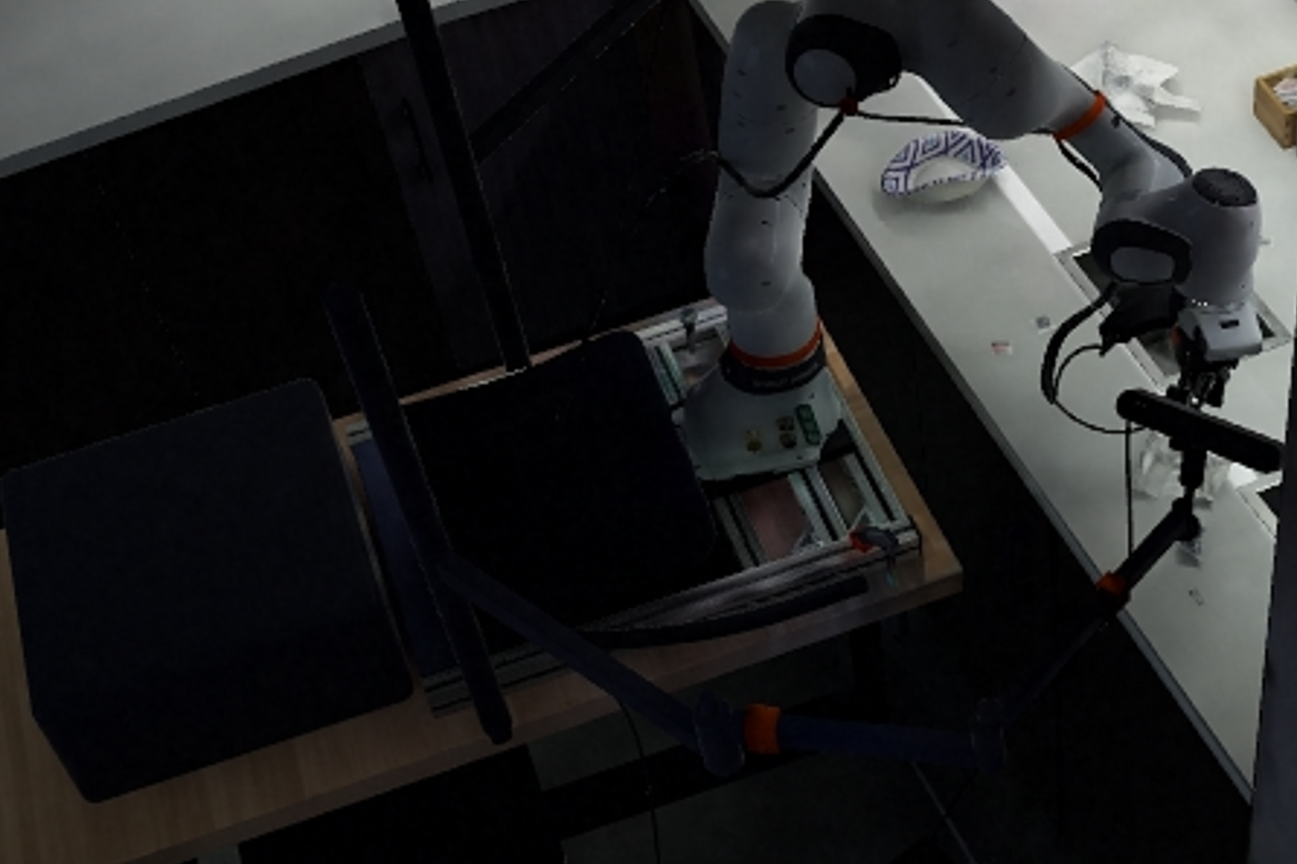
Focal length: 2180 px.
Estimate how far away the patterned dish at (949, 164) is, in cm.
306.3
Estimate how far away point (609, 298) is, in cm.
401.4
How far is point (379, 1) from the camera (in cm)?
347.6
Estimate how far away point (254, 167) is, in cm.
353.7
